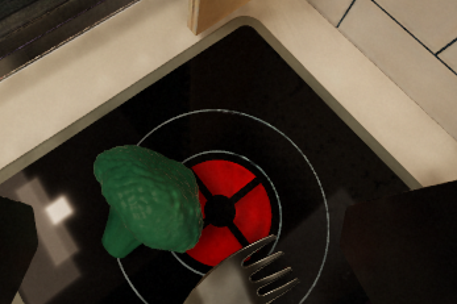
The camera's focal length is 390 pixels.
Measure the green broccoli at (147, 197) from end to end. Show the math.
Actual size ≈ 4.4 cm
Endpoints: (142, 147), (154, 248)
Size in the image = √((154 - 142)² + (248 - 147)²) = 102 px
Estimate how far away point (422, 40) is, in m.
0.195
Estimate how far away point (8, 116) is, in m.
0.214
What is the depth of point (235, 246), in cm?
18.5
